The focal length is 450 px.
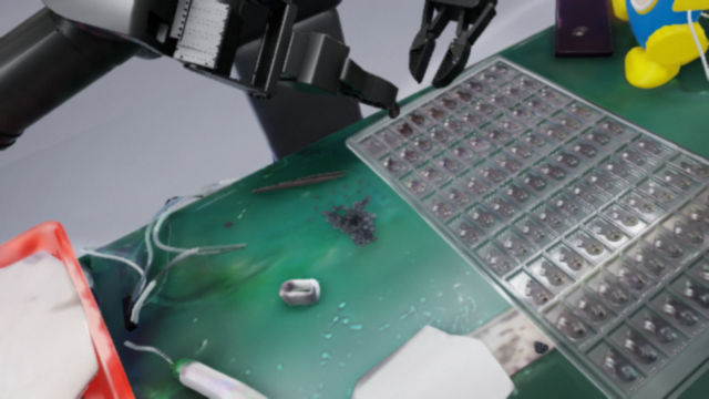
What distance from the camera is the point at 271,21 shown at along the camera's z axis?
1.586ft

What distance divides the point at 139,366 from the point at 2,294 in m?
0.150

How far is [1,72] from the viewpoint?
0.406 m

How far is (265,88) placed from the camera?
0.458 meters

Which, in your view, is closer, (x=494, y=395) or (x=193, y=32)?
(x=494, y=395)

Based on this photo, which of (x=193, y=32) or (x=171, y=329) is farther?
(x=171, y=329)

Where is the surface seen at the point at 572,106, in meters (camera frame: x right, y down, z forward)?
(0.289, -0.123, 0.592)

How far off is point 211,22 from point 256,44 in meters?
0.239

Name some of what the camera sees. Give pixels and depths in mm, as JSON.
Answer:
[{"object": "thin curved tube", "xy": [134, 314], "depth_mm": 498}, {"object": "compartment tray", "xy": [557, 200], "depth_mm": 501}, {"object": "dark rectangular phone", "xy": [565, 22], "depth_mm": 717}, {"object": "hollow rounded rectangular ring", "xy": [290, 296], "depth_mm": 472}]

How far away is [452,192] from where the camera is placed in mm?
537

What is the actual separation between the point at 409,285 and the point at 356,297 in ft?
0.192

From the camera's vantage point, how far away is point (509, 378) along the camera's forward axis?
1.283 feet

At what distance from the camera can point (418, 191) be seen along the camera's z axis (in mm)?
549

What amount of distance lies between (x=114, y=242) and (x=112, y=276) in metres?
0.059

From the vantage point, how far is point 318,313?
0.476 metres

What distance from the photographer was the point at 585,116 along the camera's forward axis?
1.889 ft

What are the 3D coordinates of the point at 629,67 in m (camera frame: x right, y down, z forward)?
(0.385, -0.185, 0.622)

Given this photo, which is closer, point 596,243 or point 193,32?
point 193,32
